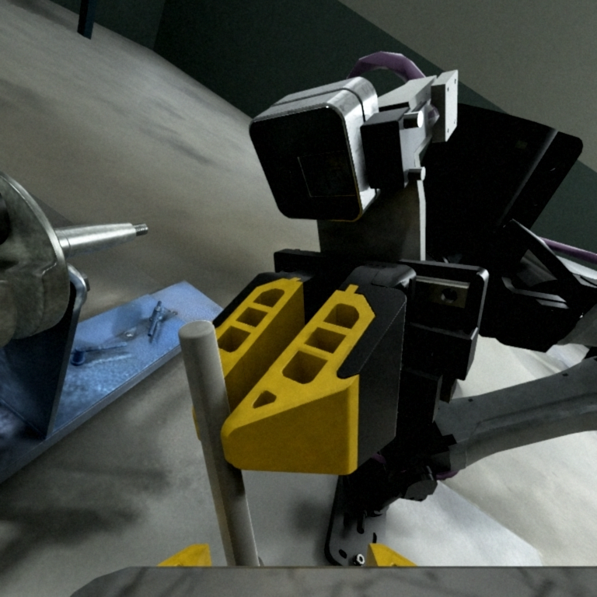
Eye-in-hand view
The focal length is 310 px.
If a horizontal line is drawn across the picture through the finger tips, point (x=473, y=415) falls above it.
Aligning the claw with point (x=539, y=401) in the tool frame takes 24.9 centimetres right and 9.5 centimetres down.
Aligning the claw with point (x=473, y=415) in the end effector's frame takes 18.7 centimetres right and 11.4 centimetres down.
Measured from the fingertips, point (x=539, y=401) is 33.2 centimetres away.
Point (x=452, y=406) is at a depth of 33.9 centimetres.
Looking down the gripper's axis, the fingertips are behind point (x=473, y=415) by 20.0 centimetres.
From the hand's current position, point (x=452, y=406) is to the right.
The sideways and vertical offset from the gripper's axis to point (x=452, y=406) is 17.2 centimetres right and 11.5 centimetres down.
